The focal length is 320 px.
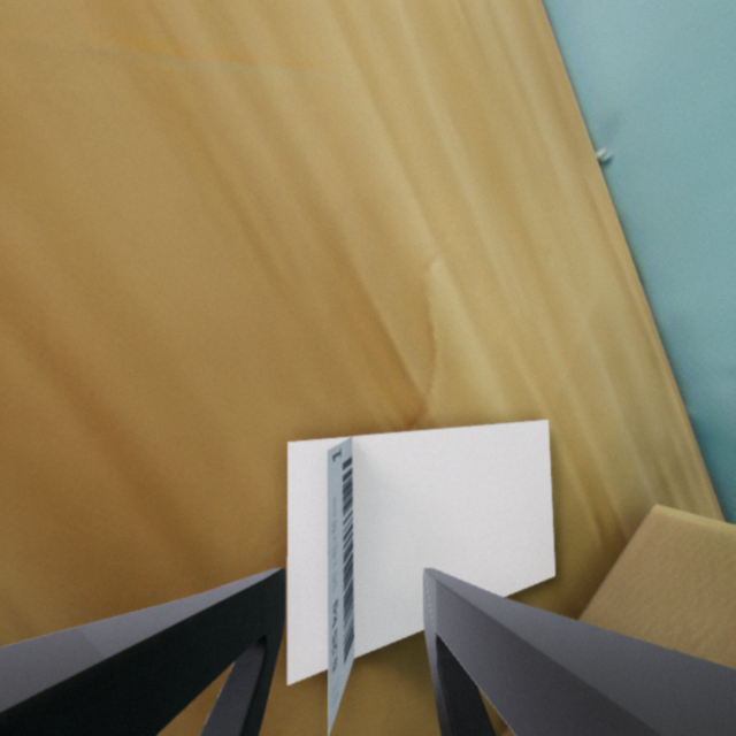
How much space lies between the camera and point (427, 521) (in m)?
0.126

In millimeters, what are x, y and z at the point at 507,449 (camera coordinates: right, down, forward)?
(65, 38, 147)

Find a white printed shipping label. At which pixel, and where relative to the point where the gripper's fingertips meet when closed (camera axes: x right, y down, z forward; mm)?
(342, 588), offset (-5, 12, 20)

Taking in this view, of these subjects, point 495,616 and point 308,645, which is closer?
point 495,616

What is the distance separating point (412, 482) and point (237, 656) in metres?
0.082

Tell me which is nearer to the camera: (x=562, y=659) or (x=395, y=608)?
(x=562, y=659)

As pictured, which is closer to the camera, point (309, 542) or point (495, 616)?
point (495, 616)

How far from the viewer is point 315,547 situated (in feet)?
0.350

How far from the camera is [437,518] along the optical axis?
0.128m

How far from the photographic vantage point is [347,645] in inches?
4.07

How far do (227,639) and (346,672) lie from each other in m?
0.078

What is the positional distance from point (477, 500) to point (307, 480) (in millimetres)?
77

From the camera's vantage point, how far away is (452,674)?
0.061m

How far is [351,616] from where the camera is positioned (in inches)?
4.25

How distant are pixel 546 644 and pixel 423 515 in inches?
3.90

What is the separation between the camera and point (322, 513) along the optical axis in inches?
4.26

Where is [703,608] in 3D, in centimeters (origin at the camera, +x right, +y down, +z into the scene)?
(14.2, 10.2, 13.5)

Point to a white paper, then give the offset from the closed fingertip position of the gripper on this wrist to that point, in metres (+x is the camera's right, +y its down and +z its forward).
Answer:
(449, 508), offset (0.037, 0.001, 0.051)

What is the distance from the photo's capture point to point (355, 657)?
0.362ft
